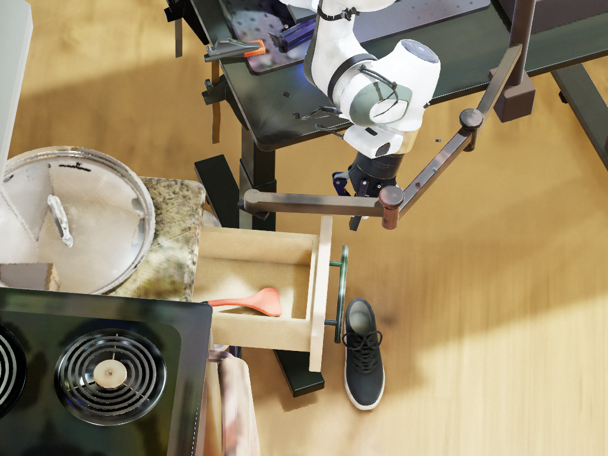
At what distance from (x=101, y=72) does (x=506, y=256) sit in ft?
3.347

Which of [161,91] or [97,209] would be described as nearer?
[97,209]

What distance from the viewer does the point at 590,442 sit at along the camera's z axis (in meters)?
4.254

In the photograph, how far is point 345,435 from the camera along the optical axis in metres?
4.248

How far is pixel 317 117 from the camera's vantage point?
338.9 cm

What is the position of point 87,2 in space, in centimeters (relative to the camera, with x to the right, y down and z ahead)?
(-50.4, -52.5, 488.9)

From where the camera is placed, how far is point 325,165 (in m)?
4.636

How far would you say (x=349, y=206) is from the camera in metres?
3.269

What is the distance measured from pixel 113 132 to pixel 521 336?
3.352 ft

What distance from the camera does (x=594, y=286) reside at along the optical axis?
14.673 feet

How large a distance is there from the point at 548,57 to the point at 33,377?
109.7cm

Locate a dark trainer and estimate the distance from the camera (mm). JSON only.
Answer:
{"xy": [369, 392], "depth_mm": 4252}

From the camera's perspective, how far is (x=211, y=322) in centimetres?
344.1

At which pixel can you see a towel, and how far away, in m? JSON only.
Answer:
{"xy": [234, 368], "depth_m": 3.303}

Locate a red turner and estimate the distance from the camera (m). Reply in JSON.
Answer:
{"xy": [268, 302], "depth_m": 3.525}

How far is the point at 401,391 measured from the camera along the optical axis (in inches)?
169.72

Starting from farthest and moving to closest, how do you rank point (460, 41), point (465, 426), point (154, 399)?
point (465, 426)
point (460, 41)
point (154, 399)

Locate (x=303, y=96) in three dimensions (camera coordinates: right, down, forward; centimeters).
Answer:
(-0.2, -22.7, 362.4)

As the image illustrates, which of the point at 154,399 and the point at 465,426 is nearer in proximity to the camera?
the point at 154,399

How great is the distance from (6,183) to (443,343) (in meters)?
1.215
